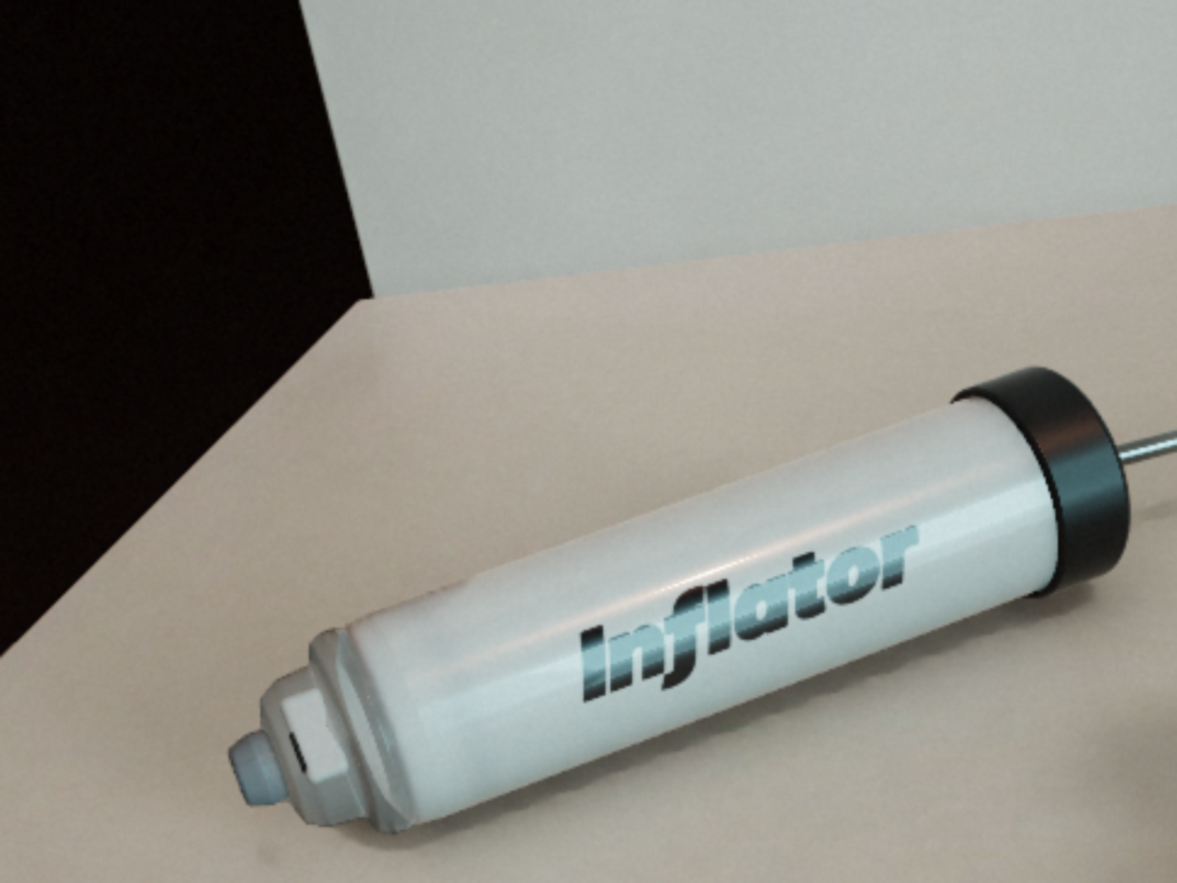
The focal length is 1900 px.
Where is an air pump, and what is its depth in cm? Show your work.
Pixel: (475, 645)
Opposite edges: (772, 469), (845, 663)
Size in the image = √((845 − 772)² + (663 − 469)²) = 207 px
Real size ≈ 3.4 cm
Depth = focal length × real size ÷ size in the image = 1900 × 3.4 ÷ 207 = 31.2 cm
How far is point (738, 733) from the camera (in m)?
0.311
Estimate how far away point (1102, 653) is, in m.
0.308
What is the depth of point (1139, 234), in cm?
47.6
